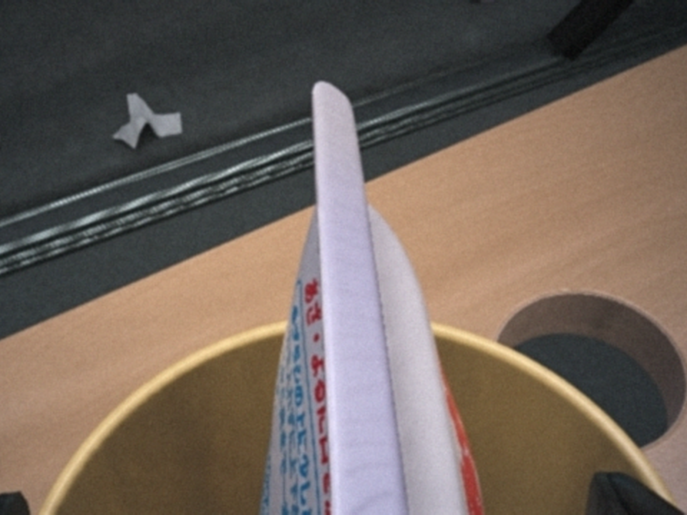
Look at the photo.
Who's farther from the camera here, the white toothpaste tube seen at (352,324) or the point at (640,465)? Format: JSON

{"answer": "point at (640,465)"}

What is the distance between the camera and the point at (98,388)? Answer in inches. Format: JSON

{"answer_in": 10.1}

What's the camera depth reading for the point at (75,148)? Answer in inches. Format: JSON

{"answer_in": 47.8}

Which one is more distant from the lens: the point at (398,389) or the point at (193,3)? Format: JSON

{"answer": "point at (193,3)"}

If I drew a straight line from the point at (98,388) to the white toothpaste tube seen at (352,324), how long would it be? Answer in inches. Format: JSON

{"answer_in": 7.7}

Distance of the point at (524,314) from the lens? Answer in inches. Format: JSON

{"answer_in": 10.9}

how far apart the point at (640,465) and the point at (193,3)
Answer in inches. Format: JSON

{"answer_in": 53.6}

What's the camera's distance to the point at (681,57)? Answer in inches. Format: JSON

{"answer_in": 13.3}

